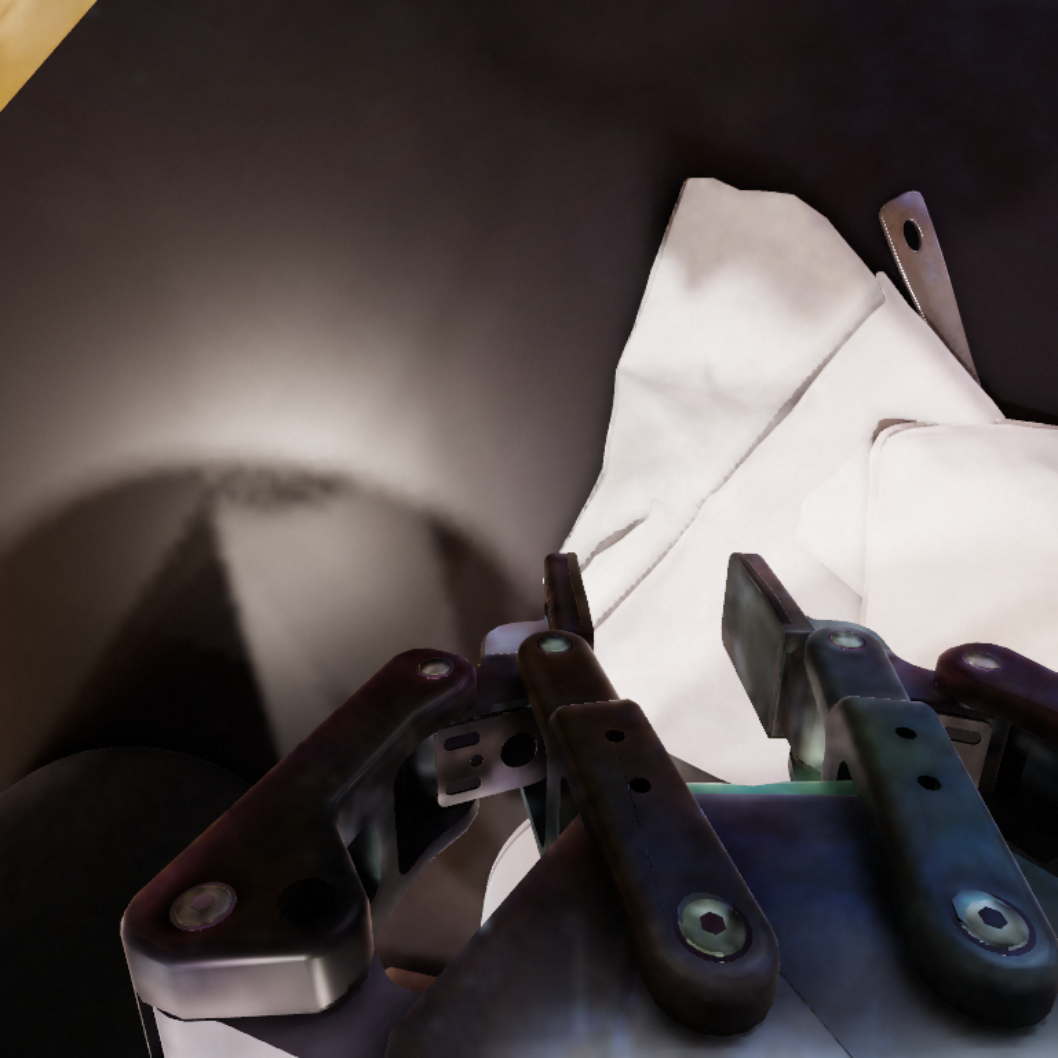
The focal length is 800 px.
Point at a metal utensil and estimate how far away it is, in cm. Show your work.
Pixel: (934, 278)
Edges: (913, 301), (951, 287)
Size in pixels = sqrt((951 - 913)**2 + (301 - 287)**2) = 40 px
Actual size ~ 1.7 cm
Distance from the camera = focal length * actual size / size in pixels = 800 * 1.7 / 40 = 34.0 cm
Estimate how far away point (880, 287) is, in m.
0.332
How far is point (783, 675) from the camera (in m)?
0.137
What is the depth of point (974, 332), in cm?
35.5
